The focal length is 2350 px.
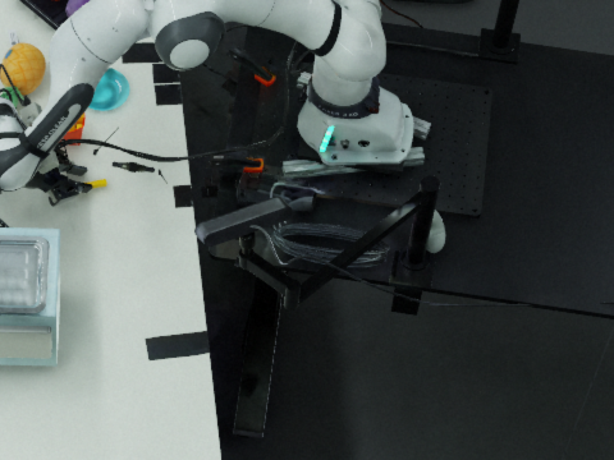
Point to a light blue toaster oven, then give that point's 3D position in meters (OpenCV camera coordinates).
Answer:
(14, 345), at (-0.508, 0.201, 4.078)

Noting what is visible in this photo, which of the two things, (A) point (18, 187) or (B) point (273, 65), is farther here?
(B) point (273, 65)

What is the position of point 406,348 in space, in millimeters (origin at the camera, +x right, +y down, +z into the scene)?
(220, 262, 5200)

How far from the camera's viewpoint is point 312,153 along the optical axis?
444.0 centimetres

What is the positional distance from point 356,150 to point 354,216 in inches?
4.96

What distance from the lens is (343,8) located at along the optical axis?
4.125 m

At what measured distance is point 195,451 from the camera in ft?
13.575

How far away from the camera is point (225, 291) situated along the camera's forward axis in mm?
5238

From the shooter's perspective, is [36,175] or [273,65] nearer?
[36,175]

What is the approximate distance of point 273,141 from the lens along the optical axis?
4.286 m

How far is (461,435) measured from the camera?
16.713 ft

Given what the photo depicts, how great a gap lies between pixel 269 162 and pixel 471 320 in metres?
0.961

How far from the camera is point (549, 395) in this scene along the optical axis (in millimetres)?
5167

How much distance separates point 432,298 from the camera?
527.7 cm

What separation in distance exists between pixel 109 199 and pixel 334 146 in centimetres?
43.6

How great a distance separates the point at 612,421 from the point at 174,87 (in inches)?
51.08

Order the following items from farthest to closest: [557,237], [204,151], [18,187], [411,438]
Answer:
1. [204,151]
2. [411,438]
3. [557,237]
4. [18,187]

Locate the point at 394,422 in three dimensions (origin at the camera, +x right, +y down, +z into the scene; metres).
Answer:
(0.190, 0.418, 5.097)
